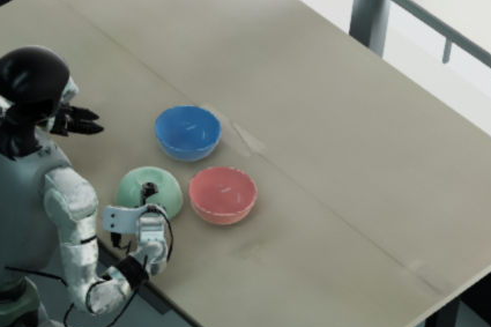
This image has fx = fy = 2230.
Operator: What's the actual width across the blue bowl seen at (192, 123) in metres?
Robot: 0.13
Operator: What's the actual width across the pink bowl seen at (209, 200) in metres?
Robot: 0.13
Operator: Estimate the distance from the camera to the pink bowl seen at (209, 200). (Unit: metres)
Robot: 4.38
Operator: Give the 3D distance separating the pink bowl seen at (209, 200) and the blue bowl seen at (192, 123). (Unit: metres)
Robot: 0.21
